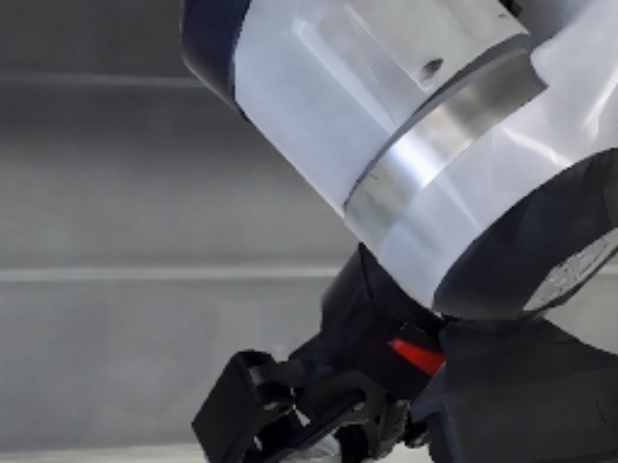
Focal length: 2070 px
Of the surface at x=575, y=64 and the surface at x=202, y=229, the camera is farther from the surface at x=202, y=229.
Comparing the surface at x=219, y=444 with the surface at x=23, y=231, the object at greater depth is the surface at x=23, y=231.
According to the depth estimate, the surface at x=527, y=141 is 706 mm from the camera.
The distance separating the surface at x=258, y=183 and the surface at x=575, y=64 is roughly 441 mm.
